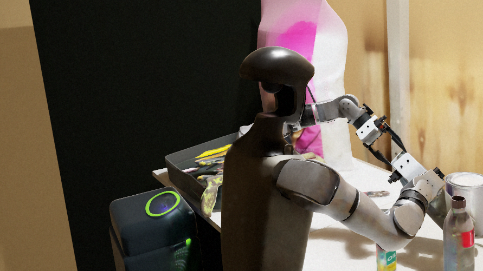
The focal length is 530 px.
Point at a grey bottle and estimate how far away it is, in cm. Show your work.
Pixel: (455, 220)
Edges: (443, 242), (474, 242)
Apparent span = 474 − 443 = 31 px
Real span ≈ 6.2 cm
Distance = focal length × real span / apparent span = 530 × 6.2 / 31 = 106.0 cm
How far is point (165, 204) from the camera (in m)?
1.616
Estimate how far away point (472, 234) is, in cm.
108.9
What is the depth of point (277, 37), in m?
1.767
